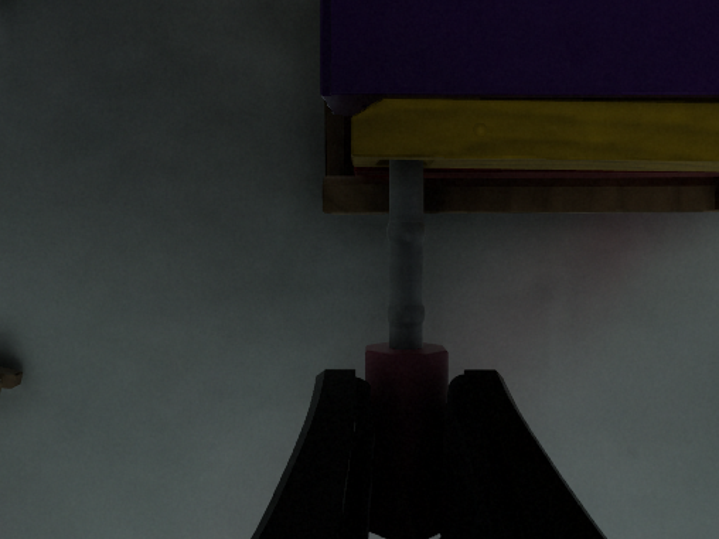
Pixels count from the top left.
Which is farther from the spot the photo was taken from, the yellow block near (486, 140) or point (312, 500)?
yellow block near (486, 140)
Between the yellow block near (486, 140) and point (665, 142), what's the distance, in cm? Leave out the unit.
2.2
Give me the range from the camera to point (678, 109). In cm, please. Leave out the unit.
8.5
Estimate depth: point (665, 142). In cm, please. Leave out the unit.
8.5
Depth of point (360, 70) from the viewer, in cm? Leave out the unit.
8.4
